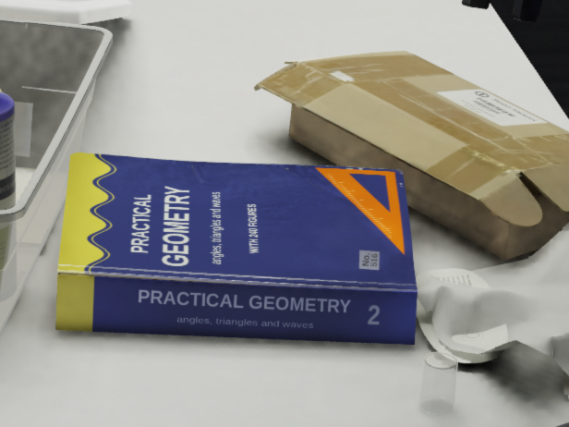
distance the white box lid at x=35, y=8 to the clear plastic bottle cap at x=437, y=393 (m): 0.47
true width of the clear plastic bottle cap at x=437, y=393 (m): 0.02
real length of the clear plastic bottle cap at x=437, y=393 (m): 0.04
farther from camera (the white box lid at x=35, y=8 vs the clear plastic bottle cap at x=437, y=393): white box lid
